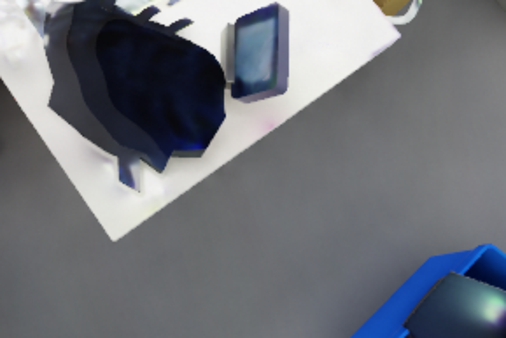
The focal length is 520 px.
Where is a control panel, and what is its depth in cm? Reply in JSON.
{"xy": [249, 72], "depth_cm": 121.3}
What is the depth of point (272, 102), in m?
1.297
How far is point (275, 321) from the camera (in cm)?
208.7
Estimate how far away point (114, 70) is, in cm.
119.1
